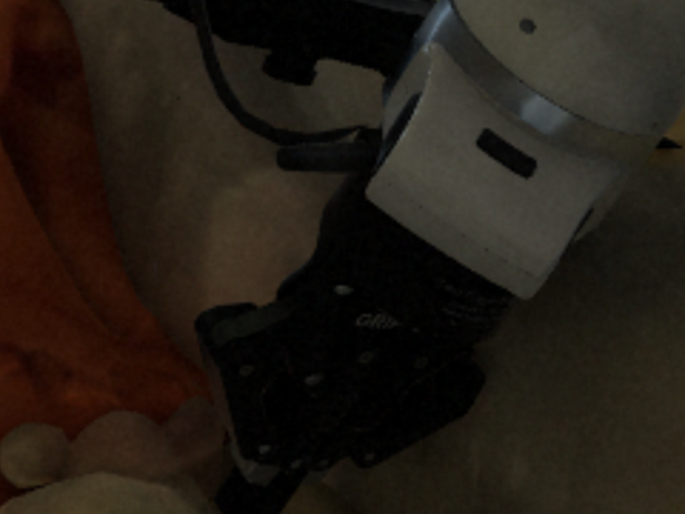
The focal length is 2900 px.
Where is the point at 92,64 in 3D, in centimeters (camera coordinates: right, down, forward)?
(-10.5, -8.1, 121.6)

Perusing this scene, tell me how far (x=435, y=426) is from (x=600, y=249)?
3.63 inches

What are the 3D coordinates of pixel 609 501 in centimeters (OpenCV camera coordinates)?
(9.4, 8.6, 102.7)

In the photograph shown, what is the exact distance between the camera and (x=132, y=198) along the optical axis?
119.6 cm

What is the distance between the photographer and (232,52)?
1.170 metres

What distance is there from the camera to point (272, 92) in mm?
1158

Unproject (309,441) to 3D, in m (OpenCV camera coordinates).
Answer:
(-0.012, 0.065, 1.033)

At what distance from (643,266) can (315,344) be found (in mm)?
120

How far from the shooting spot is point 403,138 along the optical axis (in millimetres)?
906

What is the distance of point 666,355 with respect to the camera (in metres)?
1.002

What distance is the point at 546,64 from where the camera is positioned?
3.021 feet

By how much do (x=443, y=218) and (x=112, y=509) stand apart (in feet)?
0.722

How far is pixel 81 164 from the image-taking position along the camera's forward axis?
1217 millimetres

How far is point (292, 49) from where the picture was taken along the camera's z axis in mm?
994

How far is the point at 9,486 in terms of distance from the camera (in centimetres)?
112.8
